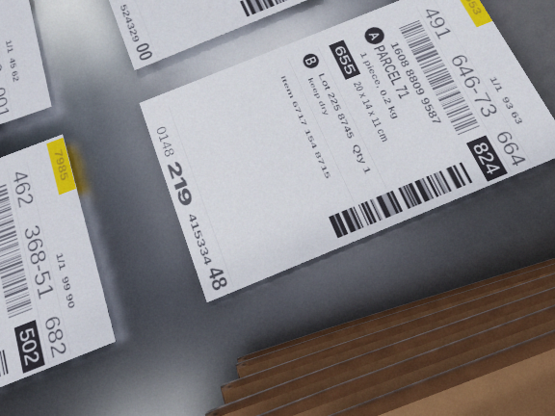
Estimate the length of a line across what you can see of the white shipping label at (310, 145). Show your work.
True size ≈ 13.2 cm
Endpoints: (173, 202), (517, 60)
Size in the image = √((517 - 173)² + (202 - 60)²) = 372 px
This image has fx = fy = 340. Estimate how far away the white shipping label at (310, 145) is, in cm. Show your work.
Depth = focal length · true size / size in the image = 340 · 13.2 / 372 = 12.1 cm
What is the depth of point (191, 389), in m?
0.11
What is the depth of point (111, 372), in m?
0.11
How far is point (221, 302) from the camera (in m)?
0.11
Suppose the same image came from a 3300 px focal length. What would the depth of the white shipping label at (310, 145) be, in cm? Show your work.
Depth = focal length · true size / size in the image = 3300 · 13.2 / 372 = 117.1 cm
